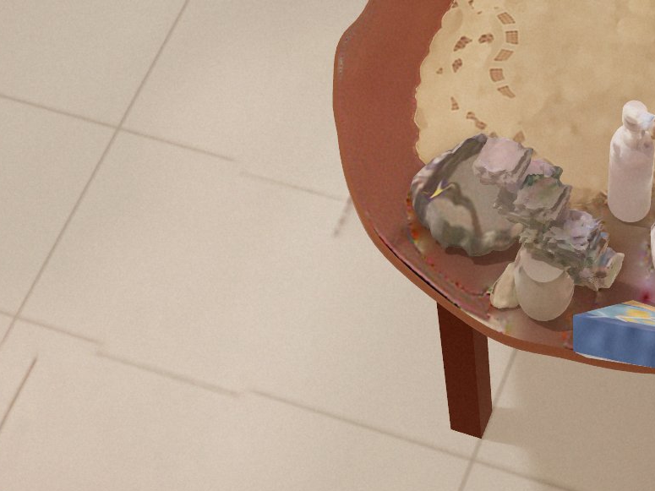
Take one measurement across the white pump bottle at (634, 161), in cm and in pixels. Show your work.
Real size ≈ 4.5 cm
Opposite edges: (609, 160), (654, 162)
Size in the image = √((654 − 609)² + (162 − 160)²) = 45 px
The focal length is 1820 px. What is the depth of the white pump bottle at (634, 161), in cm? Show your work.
Distance = focal length × real size / size in the image = 1820 × 4.5 / 45 = 182.0 cm
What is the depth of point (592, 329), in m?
1.715
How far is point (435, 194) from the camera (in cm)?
190.9
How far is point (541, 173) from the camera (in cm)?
176.0
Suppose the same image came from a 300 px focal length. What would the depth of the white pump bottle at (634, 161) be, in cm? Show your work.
Distance = focal length × real size / size in the image = 300 × 4.5 / 45 = 30.0 cm
